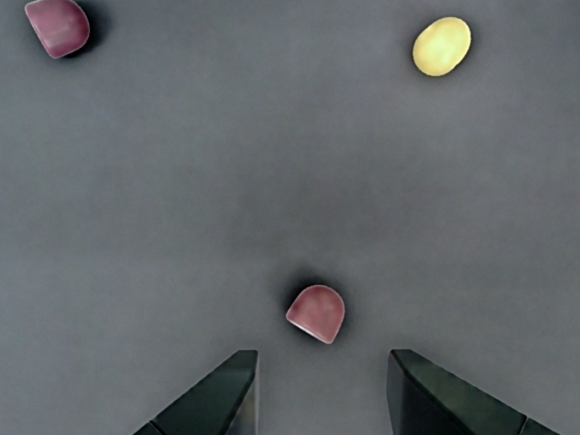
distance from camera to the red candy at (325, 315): 0.130 meters
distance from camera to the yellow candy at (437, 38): 0.136 meters
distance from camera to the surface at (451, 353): 0.141 meters
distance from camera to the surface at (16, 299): 0.142 meters
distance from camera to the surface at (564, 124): 0.147 meters
